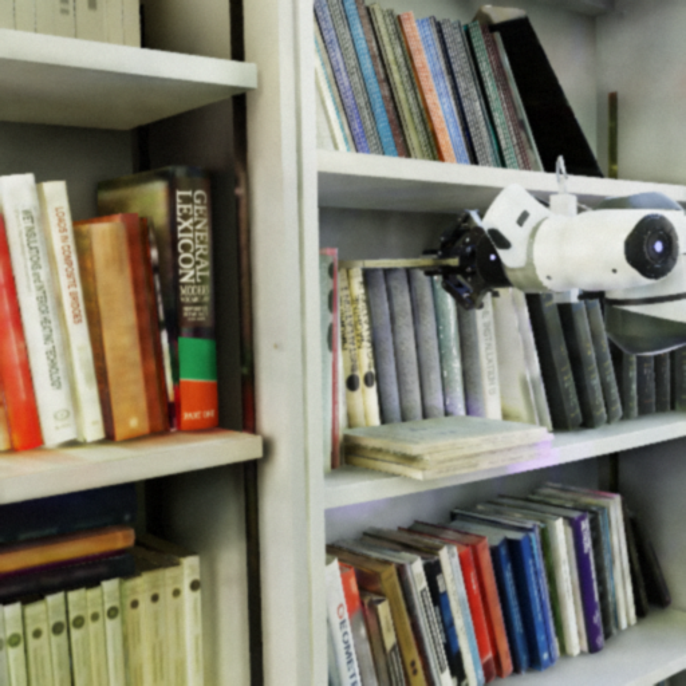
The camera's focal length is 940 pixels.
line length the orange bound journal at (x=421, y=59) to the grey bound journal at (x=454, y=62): 0.07 metres
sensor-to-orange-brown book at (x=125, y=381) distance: 1.02 metres
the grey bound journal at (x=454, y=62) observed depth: 1.38 metres
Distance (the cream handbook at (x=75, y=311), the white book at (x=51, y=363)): 0.06 metres
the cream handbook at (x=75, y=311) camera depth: 1.00 metres
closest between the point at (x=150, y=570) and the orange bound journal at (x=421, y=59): the point at (x=150, y=570)
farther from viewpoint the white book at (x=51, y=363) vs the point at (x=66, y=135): the point at (x=66, y=135)
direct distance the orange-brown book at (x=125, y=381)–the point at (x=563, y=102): 0.82 metres
